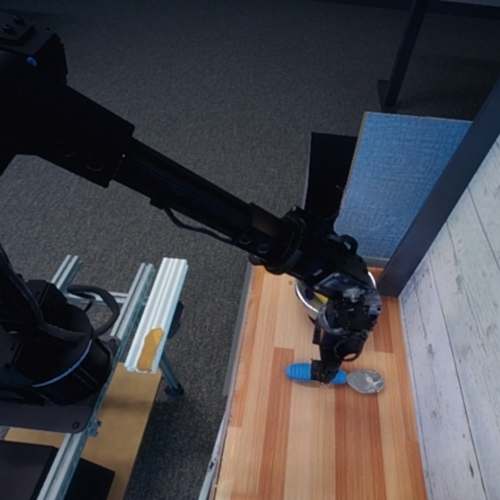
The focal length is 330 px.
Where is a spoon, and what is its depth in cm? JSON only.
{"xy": [371, 378], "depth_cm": 46.3}
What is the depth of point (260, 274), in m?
0.565
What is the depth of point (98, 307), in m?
1.102
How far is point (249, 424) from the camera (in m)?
0.422
